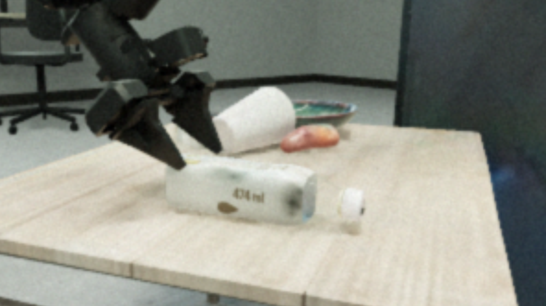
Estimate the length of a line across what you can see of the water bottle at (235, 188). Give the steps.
Actual span ≈ 19.0 cm
Opposite edges: (164, 181), (342, 201)
Apparent span = √((342 - 164)² + (201 - 181)²) = 179 px
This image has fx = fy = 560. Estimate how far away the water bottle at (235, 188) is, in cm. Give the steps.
Depth = focal length × actual span / apparent span = 560 × 19.0 / 179 = 59.4 cm
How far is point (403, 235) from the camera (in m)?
0.541
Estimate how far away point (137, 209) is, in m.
0.613
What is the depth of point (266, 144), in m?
0.923
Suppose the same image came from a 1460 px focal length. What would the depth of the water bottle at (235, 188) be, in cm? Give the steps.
Depth = focal length × actual span / apparent span = 1460 × 19.0 / 179 = 155.0 cm
